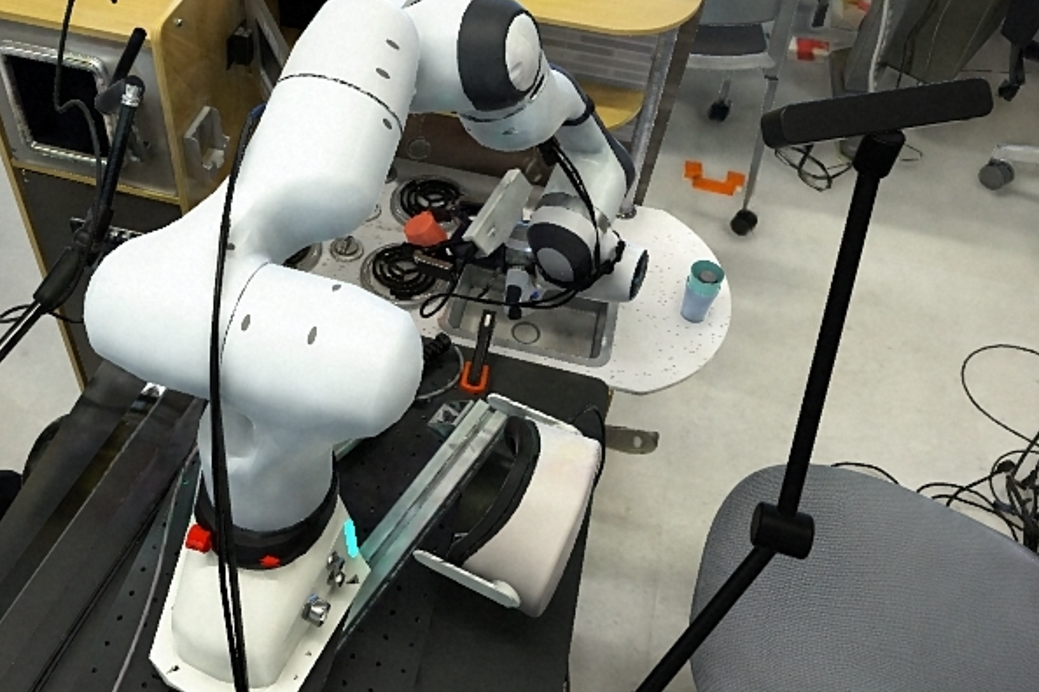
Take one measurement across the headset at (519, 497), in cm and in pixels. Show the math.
Physical size ≈ 18.9 cm
Edges: (475, 590), (557, 419)
Size in pixels = √((557 − 475)² + (590 − 419)²) = 190 px
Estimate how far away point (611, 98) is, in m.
1.412
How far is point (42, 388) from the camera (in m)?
1.976
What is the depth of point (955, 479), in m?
1.896
